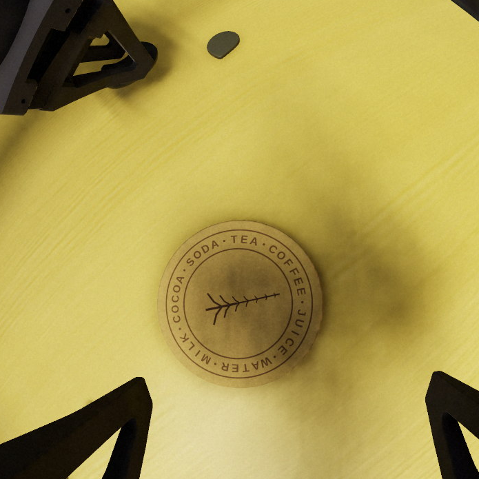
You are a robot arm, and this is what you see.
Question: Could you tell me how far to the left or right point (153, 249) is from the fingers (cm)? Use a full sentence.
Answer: In the left-right direction, point (153, 249) is displaced from the claw by 8.3 cm left.

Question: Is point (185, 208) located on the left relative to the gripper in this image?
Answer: Yes

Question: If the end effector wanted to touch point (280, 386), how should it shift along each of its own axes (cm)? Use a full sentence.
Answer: Measured from the fingertips in the gripper frame, point (280, 386) lies 0.3 cm left, 5.5 cm down and 6.2 cm forward.

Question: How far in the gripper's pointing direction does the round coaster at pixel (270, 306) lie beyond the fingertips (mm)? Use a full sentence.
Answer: The along-axis distance from the fingertips to the round coaster at pixel (270, 306) works out to 82 mm.

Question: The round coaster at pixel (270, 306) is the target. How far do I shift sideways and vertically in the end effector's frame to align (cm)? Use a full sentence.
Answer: Aligning the claw with the round coaster at pixel (270, 306) in the end effector's frame takes 0.9 cm left and 1.2 cm down.

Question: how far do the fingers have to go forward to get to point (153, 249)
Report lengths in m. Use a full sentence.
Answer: The gripper's remaining advance to be level with point (153, 249) is 0.106 m.

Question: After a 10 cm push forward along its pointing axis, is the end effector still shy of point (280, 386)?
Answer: No

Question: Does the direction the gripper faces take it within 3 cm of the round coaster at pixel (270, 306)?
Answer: Yes

